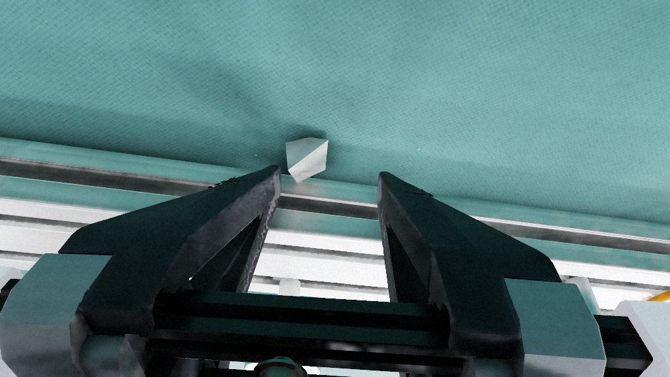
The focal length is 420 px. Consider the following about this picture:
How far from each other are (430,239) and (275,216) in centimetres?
8.9

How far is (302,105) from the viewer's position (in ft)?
0.503

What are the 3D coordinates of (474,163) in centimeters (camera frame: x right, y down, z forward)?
(5.9, -1.0, 17.7)

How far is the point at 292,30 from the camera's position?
13.0 cm

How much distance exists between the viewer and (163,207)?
106 millimetres

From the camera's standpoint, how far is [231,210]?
0.112m

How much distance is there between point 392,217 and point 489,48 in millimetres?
63

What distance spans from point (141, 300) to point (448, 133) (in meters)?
0.126

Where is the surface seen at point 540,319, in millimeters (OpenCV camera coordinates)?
(36, 23, 72)

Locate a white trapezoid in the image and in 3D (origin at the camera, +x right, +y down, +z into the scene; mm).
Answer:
(299, 151), at (-14, -14, 163)

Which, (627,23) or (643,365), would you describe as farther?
(627,23)

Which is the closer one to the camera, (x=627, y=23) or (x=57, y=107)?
(x=627, y=23)

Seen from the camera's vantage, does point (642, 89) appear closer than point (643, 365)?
No

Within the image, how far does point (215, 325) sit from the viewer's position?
3.21 inches

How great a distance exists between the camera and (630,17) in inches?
4.93

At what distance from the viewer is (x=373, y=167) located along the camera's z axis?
0.589 feet

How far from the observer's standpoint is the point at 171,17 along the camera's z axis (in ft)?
0.418

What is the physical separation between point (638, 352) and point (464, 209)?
112 millimetres
